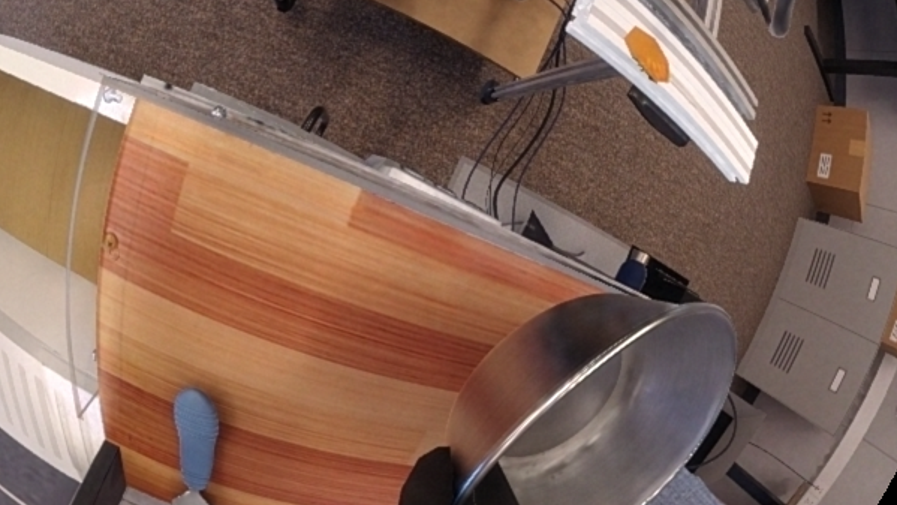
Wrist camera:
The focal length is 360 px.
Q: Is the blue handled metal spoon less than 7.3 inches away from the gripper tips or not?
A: yes
